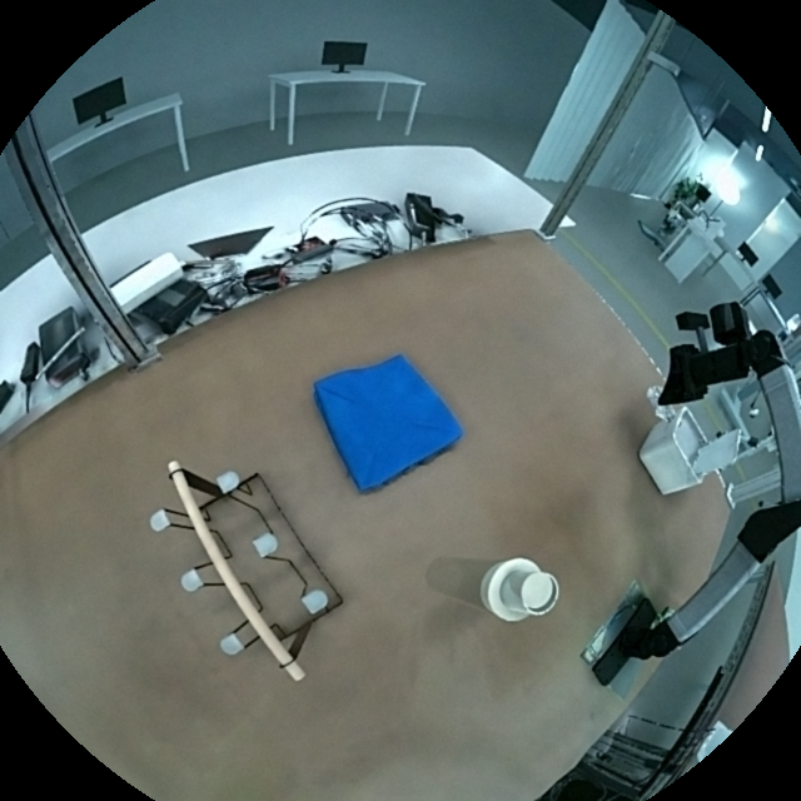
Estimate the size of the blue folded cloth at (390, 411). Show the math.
Real size: about 18.4 cm
Opposite edges: (333, 441), (432, 389)
Size in the image = sqrt((432 - 333)^2 + (441 - 389)^2) = 112 px
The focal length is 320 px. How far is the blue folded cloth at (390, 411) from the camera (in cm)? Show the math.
Depth = focal length * real size / size in the image = 320 * 18.4 / 112 = 52.6 cm
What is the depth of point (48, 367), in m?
0.392
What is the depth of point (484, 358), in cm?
63.8
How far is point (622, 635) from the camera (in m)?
0.405
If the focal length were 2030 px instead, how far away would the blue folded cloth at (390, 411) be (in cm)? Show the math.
Depth = focal length * real size / size in the image = 2030 * 18.4 / 112 = 333.5 cm
